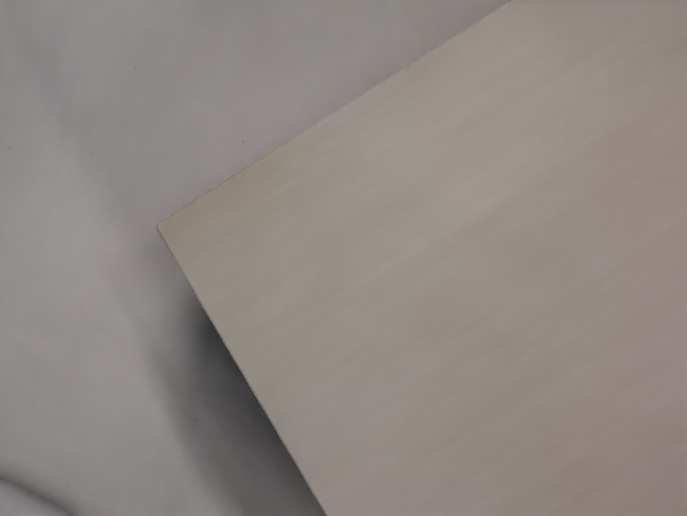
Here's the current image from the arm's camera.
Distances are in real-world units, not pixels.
Next, the distance between point x=424, y=334 and point x=128, y=412.
Answer:
11.9 cm
Next, the distance between point x=25, y=10 and point x=394, y=420.
Answer:
19.1 cm
Next, the distance between point x=101, y=141 and point x=258, y=210.
Answer:
9.8 cm
Tell me the distance between the camera and point x=128, y=412.
Answer:
23.8 cm
I need to know: is point x=424, y=334 over 7 cm from the camera? (yes/no)
Answer:
Yes
